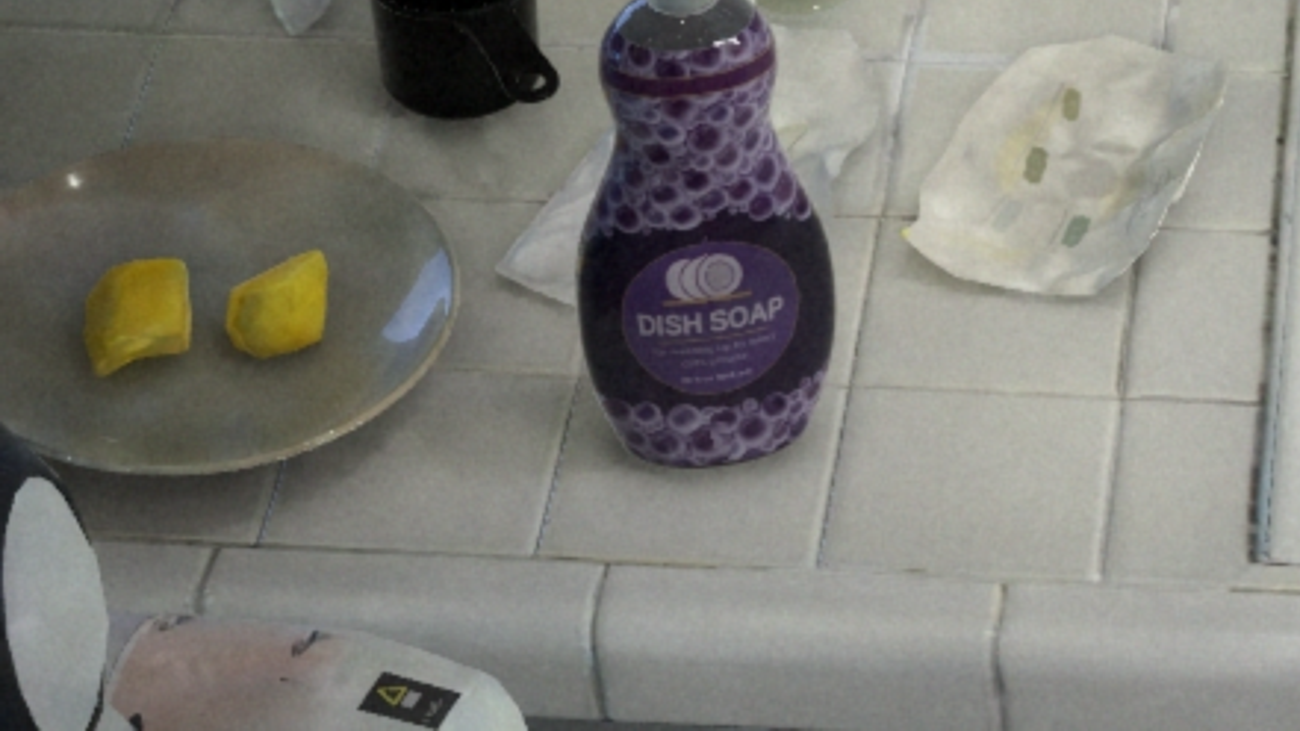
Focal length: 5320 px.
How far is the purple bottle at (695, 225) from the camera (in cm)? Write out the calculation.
Actual size ~ 9.4 cm
Edges: (583, 225), (824, 225)
Size in pixels = 824 - 583 = 241 px
Distance from the camera = focal length * actual size / size in pixels = 5320 * 9.4 / 241 = 207.5 cm
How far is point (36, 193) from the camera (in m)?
2.235
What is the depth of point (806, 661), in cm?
204.8
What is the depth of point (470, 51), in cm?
229.1
